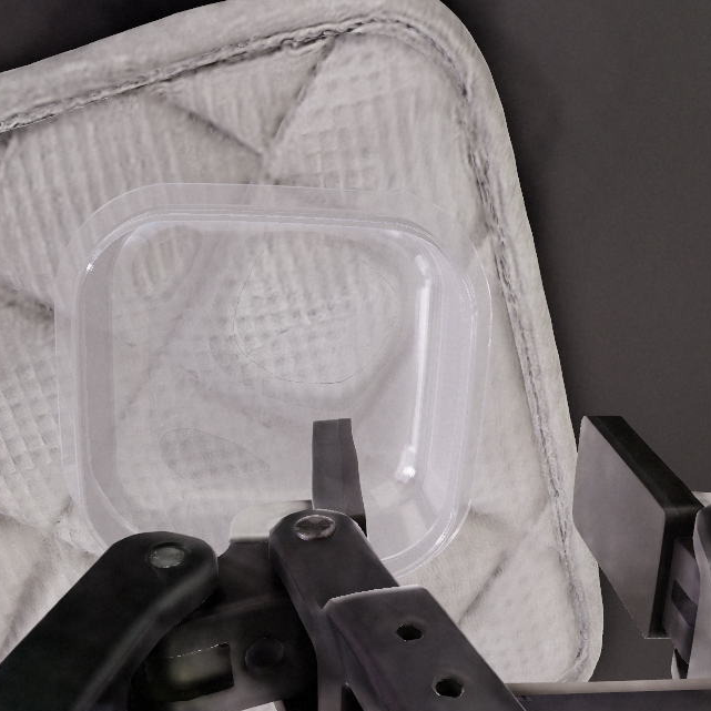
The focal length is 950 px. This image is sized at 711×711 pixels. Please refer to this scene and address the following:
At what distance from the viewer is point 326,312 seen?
222 millimetres

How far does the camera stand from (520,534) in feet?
0.825

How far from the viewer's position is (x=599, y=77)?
0.727 feet

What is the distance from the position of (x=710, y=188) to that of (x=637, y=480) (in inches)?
4.55

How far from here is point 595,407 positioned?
0.249 meters

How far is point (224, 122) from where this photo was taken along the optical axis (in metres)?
0.209

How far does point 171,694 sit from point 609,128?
16.7 centimetres

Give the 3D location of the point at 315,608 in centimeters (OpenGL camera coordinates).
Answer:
(-0.4, -2.8, -10.4)

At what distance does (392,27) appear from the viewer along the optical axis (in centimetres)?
20.5

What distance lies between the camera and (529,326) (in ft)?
0.751

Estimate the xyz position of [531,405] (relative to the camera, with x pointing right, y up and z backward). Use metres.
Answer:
(0.044, -0.012, -0.237)

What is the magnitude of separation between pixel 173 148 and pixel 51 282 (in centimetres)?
4.2

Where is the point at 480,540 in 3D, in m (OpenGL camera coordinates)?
(0.033, -0.049, -0.249)

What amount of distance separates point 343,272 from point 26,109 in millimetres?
77

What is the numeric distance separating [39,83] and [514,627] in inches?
7.07

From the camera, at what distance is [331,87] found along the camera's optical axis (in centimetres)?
20.8

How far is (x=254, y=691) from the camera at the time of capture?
11.8 centimetres
